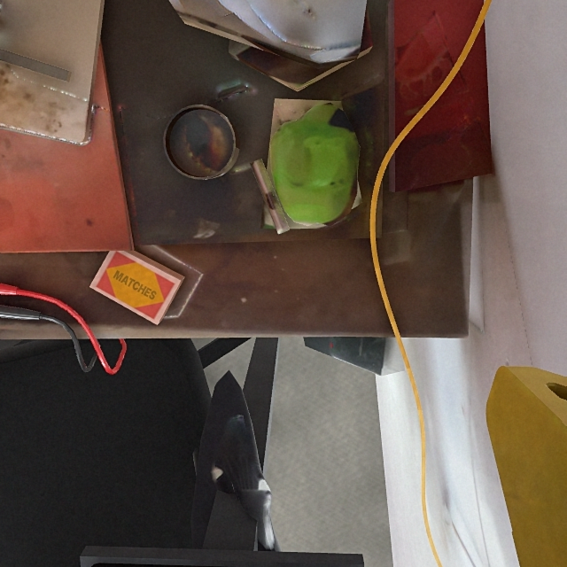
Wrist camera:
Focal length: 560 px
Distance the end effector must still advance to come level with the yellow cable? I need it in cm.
approx. 22.0 centimeters
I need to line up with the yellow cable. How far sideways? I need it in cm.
right 6.3 centimeters
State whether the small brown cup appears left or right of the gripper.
left
